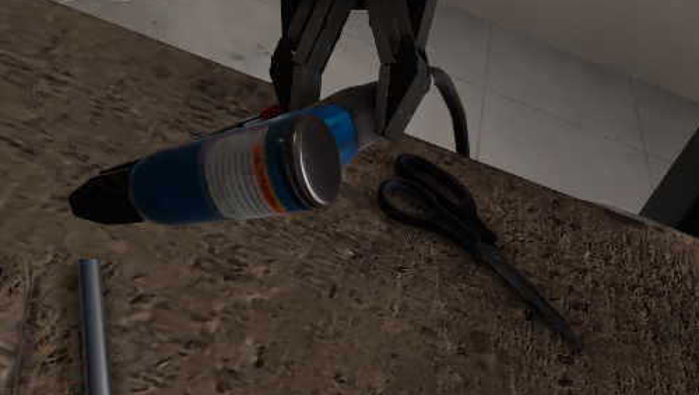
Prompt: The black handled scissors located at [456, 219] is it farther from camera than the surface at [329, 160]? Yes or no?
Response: yes

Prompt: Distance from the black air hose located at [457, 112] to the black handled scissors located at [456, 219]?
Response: about 109mm

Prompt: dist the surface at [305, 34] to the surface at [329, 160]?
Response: about 132mm

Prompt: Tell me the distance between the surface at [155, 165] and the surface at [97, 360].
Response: about 141mm

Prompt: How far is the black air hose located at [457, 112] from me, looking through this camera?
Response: about 704mm

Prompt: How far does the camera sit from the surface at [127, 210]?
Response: about 396mm

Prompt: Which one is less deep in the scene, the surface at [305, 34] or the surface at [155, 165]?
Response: the surface at [155, 165]

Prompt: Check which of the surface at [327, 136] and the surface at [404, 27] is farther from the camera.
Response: the surface at [404, 27]

